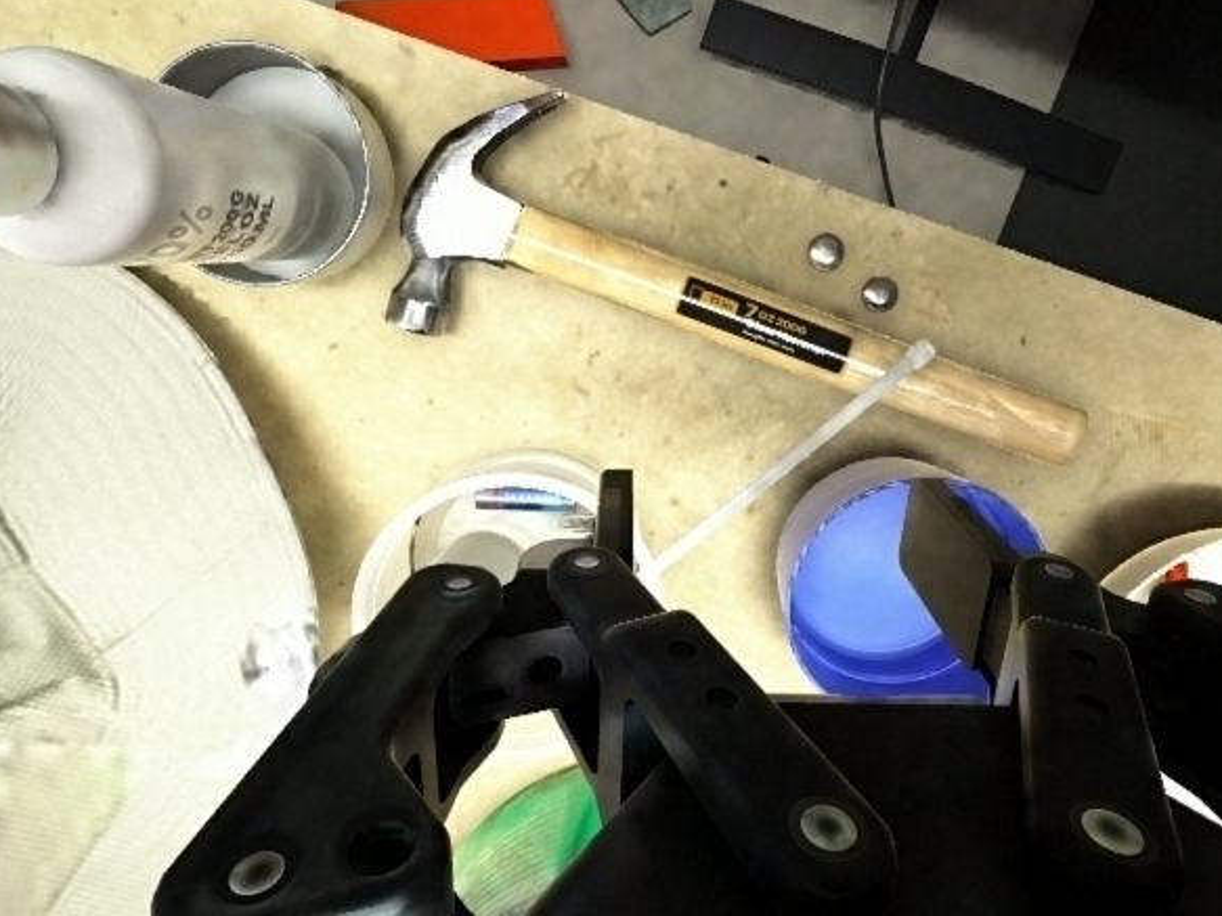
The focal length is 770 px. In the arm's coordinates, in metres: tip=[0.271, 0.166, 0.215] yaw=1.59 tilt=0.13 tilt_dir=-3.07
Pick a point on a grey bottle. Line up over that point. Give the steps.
Grey bottle: pixel (231, 204)
Going straight down, the gripper lands at: (699, 379)
Gap right in the image ≈ -0.146 m
Gap up in the image ≈ 0.064 m
Image right, in the arm's axes = (cos(yaw), sin(yaw)) = (cos(1.59), sin(1.59)) = (-0.019, 1.000)
Image up, in the arm's axes = (-sin(yaw), cos(yaw)) = (-1.000, -0.019)
Move = gap right × image right + gap up × image up = -0.146 × (-0.019, 1.000) + 0.064 × (-1.000, -0.019) = (-0.061, -0.147) m
Target = tip + move = (0.271, 0.166) + (-0.061, -0.147) = (0.210, 0.019) m
Length of the move = √((-0.061)² + (-0.147)²) = 0.159 m
Lined up to begin with (within 0.02 m)? 0.159 ≥ 0.02, so no
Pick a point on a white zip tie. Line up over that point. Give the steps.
White zip tie: pixel (919, 353)
Going straight down, the gripper lands at: (699, 379)
Gap right in the image ≈ 0.073 m
Gap up in the image ≈ 0.022 m
Image right, in the arm's axes = (cos(yaw), sin(yaw)) = (cos(1.59), sin(1.59)) = (-0.019, 1.000)
Image up, in the arm's axes = (-sin(yaw), cos(yaw)) = (-1.000, -0.019)
Move = gap right × image right + gap up × image up = 0.073 × (-0.019, 1.000) + 0.022 × (-1.000, -0.019) = (-0.023, 0.073) m
Target = tip + move = (0.271, 0.166) + (-0.023, 0.073) = (0.248, 0.239) m
Length of the move = √((-0.023)² + 0.073²) = 0.077 m
Lined up to begin with (within 0.02 m)? 0.077 ≥ 0.02, so no
